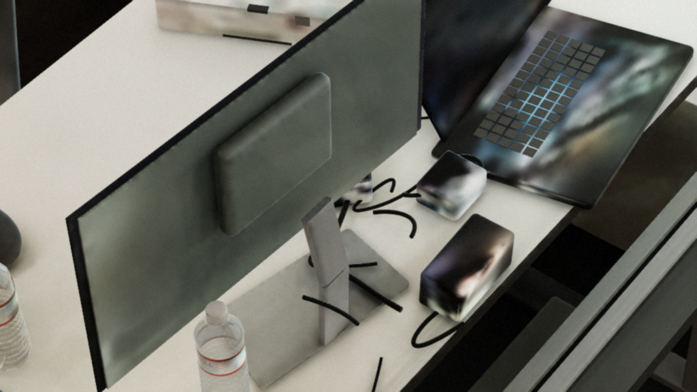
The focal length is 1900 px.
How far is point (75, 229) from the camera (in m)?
2.03
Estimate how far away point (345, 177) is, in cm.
242.9
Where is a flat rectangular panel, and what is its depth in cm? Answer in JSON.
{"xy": [176, 222], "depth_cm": 217.2}
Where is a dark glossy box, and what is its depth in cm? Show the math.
Pixel: (457, 277)
Edge pixels: (430, 308), (502, 226)
Span in pixels = √((502 − 430)² + (308 − 226)²) = 109 px
Real span ≈ 14.2 cm
Distance = focal length × real span / span in pixels = 1900 × 14.2 / 109 = 247.5 cm
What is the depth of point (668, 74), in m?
2.73
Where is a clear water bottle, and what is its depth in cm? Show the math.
Pixel: (219, 347)
Edge pixels: (196, 353), (245, 348)
Span in pixels = √((245 − 196)² + (353 − 348)²) = 49 px
Real span ≈ 5.8 cm
Distance = focal length × real span / span in pixels = 1900 × 5.8 / 49 = 224.9 cm
